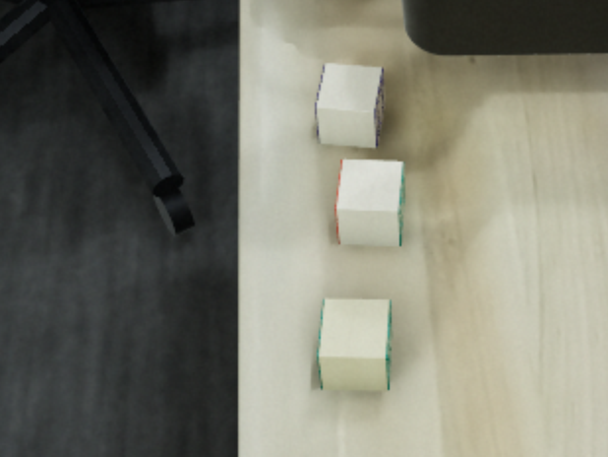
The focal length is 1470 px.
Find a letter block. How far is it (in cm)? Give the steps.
Pixel: (359, 190)
Endpoints: (369, 159), (369, 245)
Size in the image = 245 - 159 = 86 px
Physical size: about 4.1 cm
Depth = focal length * physical size / size in the image = 1470 * 4.1 / 86 = 70.1 cm
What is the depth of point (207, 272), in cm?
168.4
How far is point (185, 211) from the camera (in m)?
1.69
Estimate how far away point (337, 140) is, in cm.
73.9
